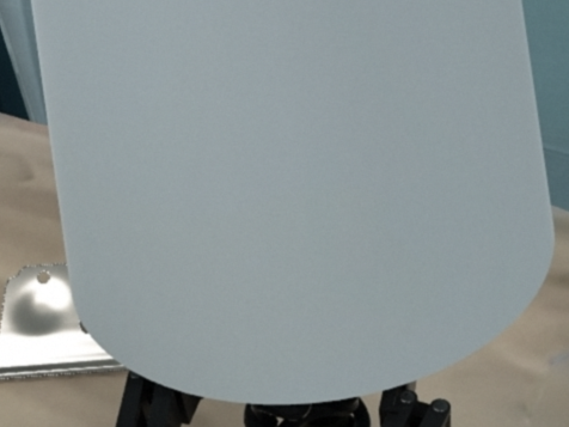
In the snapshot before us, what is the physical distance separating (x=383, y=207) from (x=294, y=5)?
2.07 inches

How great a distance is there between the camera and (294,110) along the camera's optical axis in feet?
0.629

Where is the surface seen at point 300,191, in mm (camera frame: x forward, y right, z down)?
(199, 4, -5)

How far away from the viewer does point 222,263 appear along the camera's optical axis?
209mm

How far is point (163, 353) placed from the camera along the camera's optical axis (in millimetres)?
229

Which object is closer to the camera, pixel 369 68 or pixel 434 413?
pixel 369 68

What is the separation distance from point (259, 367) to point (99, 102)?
7.8cm

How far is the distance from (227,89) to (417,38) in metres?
0.044

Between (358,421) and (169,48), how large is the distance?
20.2 cm

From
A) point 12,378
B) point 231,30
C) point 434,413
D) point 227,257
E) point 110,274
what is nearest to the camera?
point 231,30

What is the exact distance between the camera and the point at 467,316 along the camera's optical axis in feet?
0.741

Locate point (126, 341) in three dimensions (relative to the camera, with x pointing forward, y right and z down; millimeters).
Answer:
(238, -44, 35)

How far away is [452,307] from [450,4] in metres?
0.077

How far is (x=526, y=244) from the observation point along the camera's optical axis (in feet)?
0.780

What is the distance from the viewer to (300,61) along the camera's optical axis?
0.187 metres

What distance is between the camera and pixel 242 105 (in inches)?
7.54

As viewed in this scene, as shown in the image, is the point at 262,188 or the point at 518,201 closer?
the point at 262,188

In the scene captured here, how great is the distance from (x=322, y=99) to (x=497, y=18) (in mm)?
53

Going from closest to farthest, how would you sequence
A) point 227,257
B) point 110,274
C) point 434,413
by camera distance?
point 227,257, point 110,274, point 434,413

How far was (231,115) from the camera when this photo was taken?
0.193 meters

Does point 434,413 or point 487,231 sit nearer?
point 487,231

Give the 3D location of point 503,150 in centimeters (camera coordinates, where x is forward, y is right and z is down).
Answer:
(22.1, 5.6, -1.6)

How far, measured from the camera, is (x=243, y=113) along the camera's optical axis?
19.2 cm
